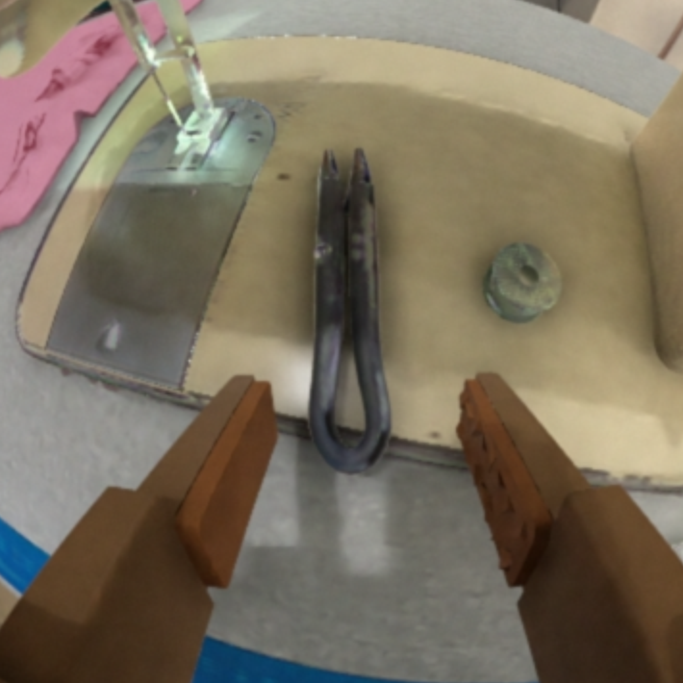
**Question:** I need the distance between the fingertips and the small bobbin.
A: 0.026 meters
B: 0.040 meters
C: 0.061 meters
D: 0.094 meters
**Answer:** C

**Question:** Before approaching the dark grey thread snips, how far must I move horizontally and vertically to be lined up?
**Answer:** Left by 0.010 meters, up by 0.015 meters

**Question:** Tell me which way, left or right, the TCP should go for the spot at <279, 62>.
A: left
B: right
**Answer:** A

**Question:** With respect to the TCP, which is closer, the spot at <439, 404> or the spot at <635, 379>?
A: the spot at <635, 379>
B: the spot at <439, 404>
**Answer:** B

**Question:** how far ahead of the gripper tips is the dark grey thread snips along its axis
A: 0.018 meters
B: 0.035 meters
**Answer:** B

**Question:** Camera distance of the spot at <279, 62>?
A: 0.127 meters
B: 0.052 meters
C: 0.082 meters
D: 0.199 meters
**Answer:** A

